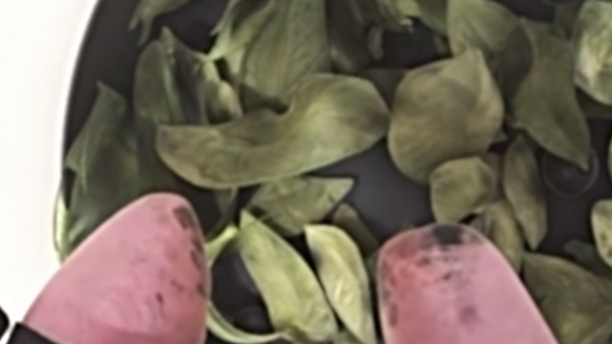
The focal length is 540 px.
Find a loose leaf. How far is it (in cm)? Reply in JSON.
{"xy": [265, 142], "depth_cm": 12.6}
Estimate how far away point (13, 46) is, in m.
0.14
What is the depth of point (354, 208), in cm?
14.2
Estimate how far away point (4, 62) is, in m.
0.14
